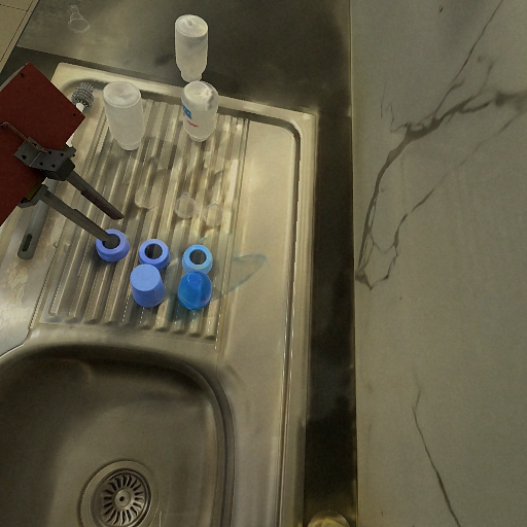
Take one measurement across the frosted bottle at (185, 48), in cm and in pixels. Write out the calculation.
Real size ≈ 5.4 cm
Opposite edges: (174, 48), (207, 48)
Size in pixels = 207 − 174 = 33 px
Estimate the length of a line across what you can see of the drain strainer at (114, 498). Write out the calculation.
Real size ≈ 8.2 cm
Opposite edges: (94, 498), (149, 498)
Size in pixels = 149 − 94 = 55 px
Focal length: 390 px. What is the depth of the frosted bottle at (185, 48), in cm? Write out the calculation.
Distance from the camera = focal length × real size ÷ size in pixels = 390 × 5.4 ÷ 33 = 63.8 cm
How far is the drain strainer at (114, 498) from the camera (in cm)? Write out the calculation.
Distance from the camera = focal length × real size ÷ size in pixels = 390 × 8.2 ÷ 55 = 58.1 cm
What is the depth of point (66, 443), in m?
0.596
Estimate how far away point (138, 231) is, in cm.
57.8
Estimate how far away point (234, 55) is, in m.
0.755
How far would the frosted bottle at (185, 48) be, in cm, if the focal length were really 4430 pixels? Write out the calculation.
Distance from the camera = focal length × real size ÷ size in pixels = 4430 × 5.4 ÷ 33 = 724.9 cm
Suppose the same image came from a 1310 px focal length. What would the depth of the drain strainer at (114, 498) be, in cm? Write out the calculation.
Distance from the camera = focal length × real size ÷ size in pixels = 1310 × 8.2 ÷ 55 = 195.3 cm
